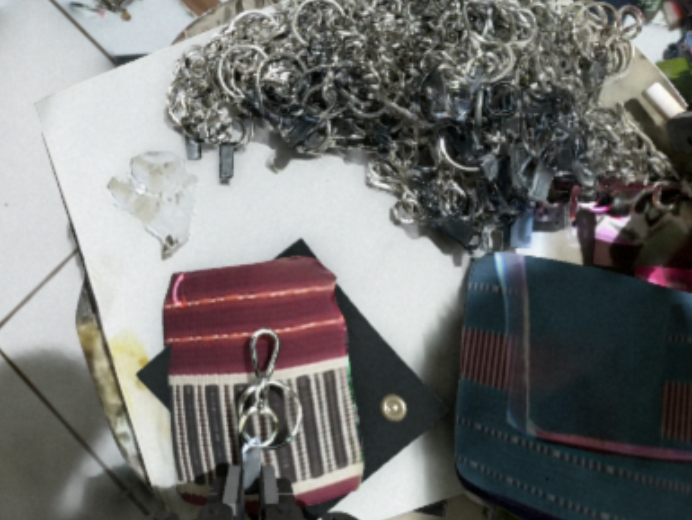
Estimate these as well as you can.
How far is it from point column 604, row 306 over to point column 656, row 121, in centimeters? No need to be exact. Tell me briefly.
Roughly 13 centimeters.
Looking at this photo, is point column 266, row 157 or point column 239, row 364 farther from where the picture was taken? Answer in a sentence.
Point column 266, row 157 is farther.
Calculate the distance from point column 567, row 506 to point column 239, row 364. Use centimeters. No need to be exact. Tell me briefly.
Around 16 centimeters.
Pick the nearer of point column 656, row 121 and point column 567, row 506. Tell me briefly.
Point column 567, row 506, by the look of it.
